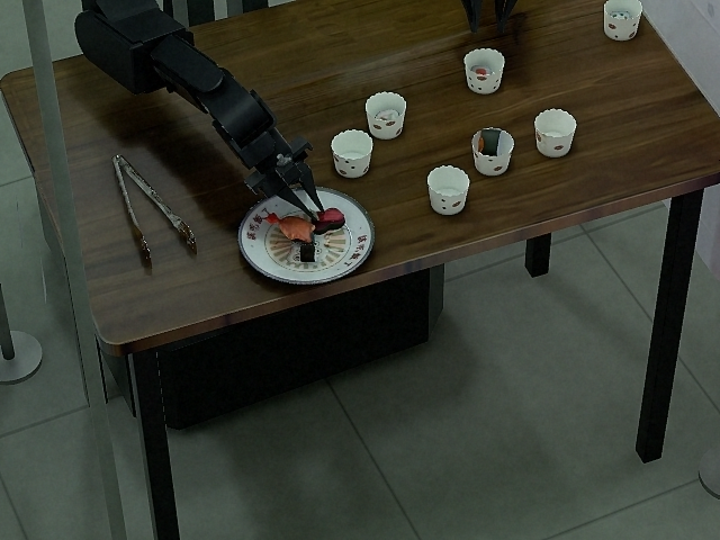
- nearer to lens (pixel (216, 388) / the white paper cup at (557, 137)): The white paper cup at (557, 137).
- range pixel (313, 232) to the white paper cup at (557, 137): 0.39m.
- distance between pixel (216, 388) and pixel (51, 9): 1.22m.
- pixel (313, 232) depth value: 2.90m.
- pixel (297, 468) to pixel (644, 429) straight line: 0.60m.
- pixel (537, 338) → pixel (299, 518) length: 0.59m.
